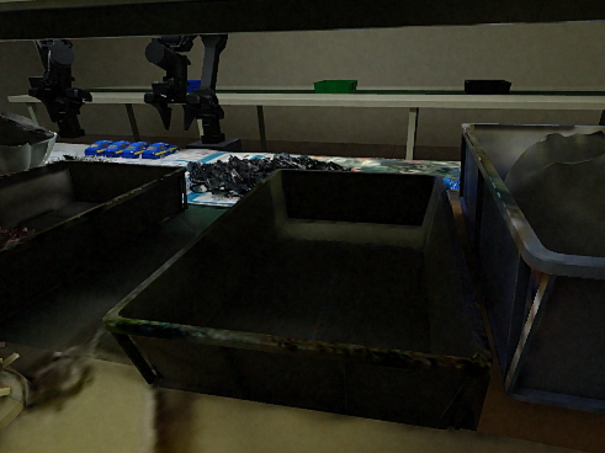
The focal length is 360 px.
Of the black tray at pixel (x=307, y=259) and the spot at (x=203, y=140), the one nearer the lens is the black tray at pixel (x=307, y=259).
From where the picture was taken, the spot at (x=155, y=318) is about 0.337 metres away.
The spot at (x=338, y=209) is at a depth of 0.649 metres.
A string stretched from the black tray at pixel (x=307, y=259) to the spot at (x=599, y=436) would measure 0.378 metres.
Straight-line distance, the spot at (x=104, y=235) to the spot at (x=116, y=233): 0.024 metres.
Seen from the camera, the spot at (x=116, y=233) lies at a depth of 0.590 metres.
The depth of the spot at (x=104, y=235) is 0.567 metres.
